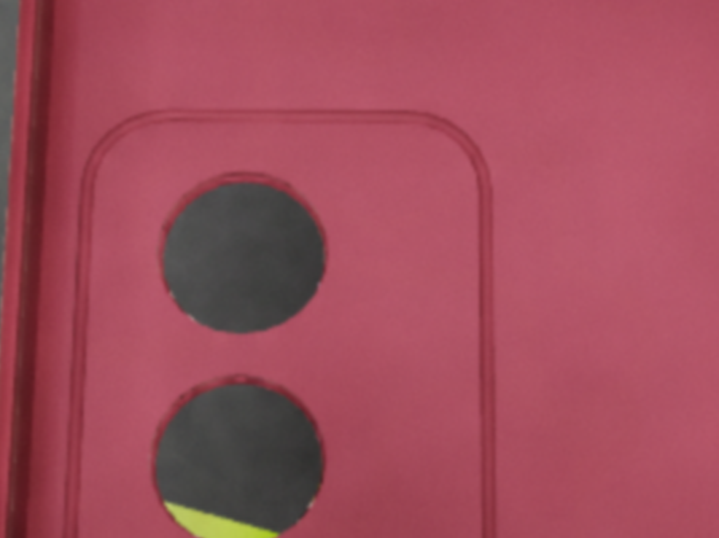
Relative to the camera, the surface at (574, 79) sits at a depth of 0.183 meters.
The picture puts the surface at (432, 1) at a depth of 0.186 meters.
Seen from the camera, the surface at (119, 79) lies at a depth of 0.184 meters.
